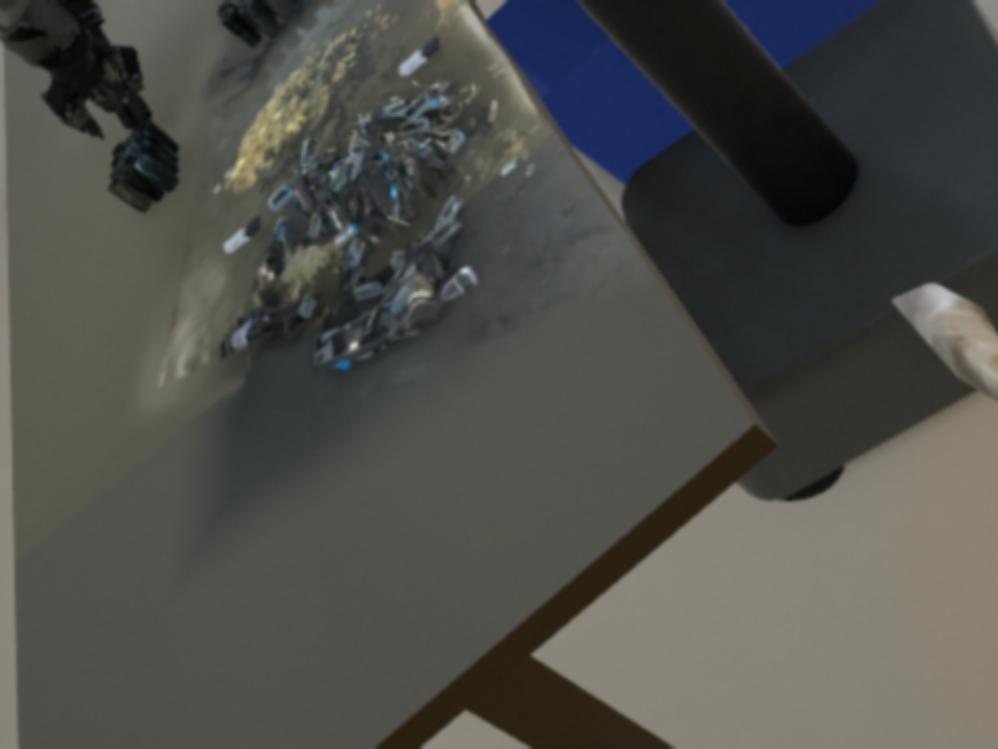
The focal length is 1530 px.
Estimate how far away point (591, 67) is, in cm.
228.3
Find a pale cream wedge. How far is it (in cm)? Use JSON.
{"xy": [959, 329], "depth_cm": 145.6}
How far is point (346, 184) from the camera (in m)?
1.528
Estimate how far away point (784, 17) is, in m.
2.332
